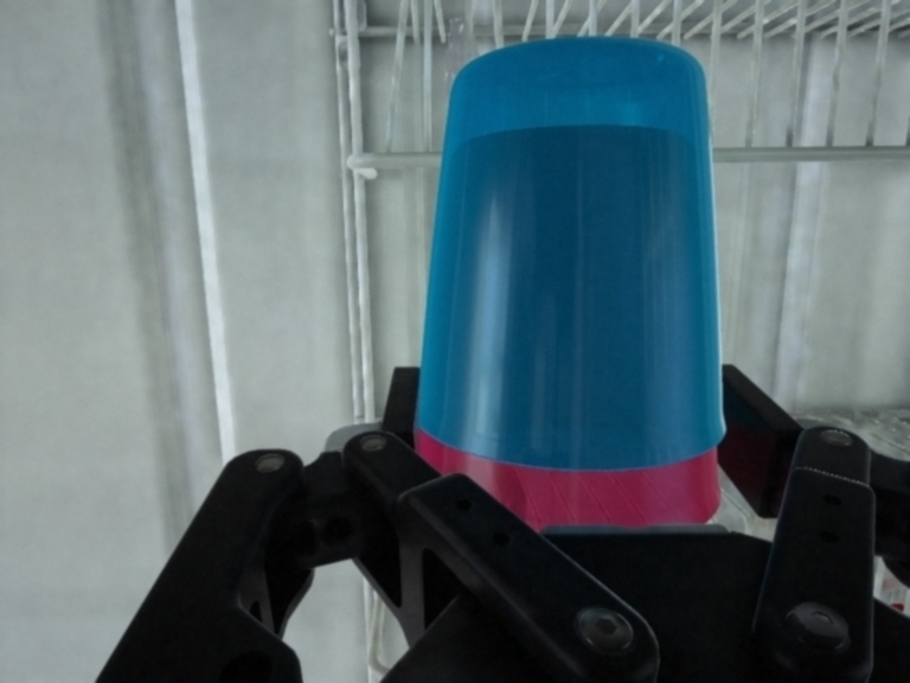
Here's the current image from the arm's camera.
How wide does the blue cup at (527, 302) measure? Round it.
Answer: ~6 cm
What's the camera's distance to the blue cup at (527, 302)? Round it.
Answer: ~12 cm
